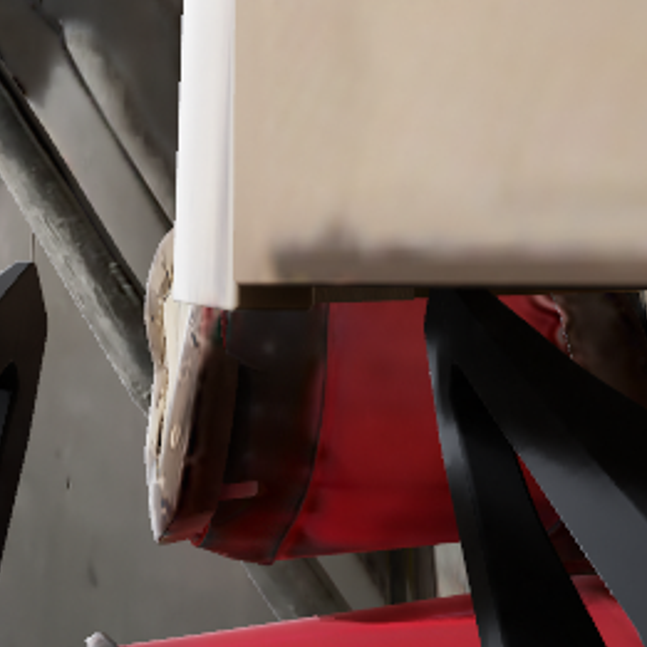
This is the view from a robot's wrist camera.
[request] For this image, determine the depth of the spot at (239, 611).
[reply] That's 773mm.
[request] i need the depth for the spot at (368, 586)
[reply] 768mm.
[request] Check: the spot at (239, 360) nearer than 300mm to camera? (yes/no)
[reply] no
